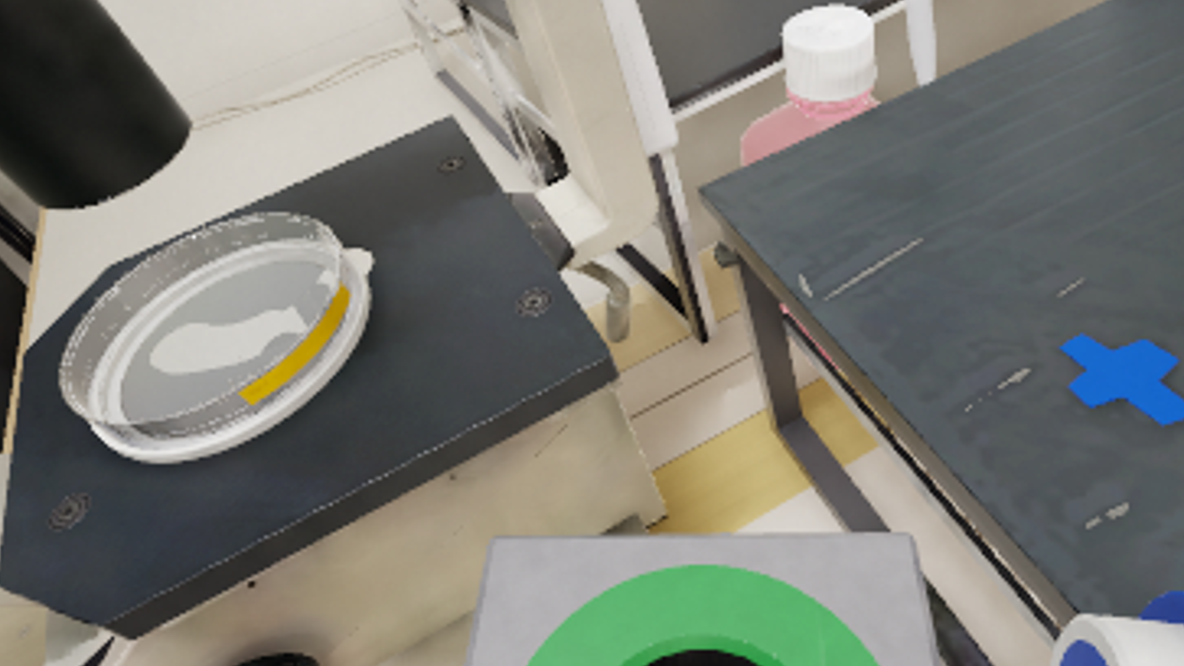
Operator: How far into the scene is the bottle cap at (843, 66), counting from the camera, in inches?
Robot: About 13.3 inches.
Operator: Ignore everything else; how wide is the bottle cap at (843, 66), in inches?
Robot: About 1.5 inches.
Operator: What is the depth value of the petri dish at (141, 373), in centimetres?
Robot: About 24.7 centimetres.
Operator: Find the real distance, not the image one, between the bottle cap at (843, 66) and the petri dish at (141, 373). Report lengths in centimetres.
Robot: About 28.2 centimetres.
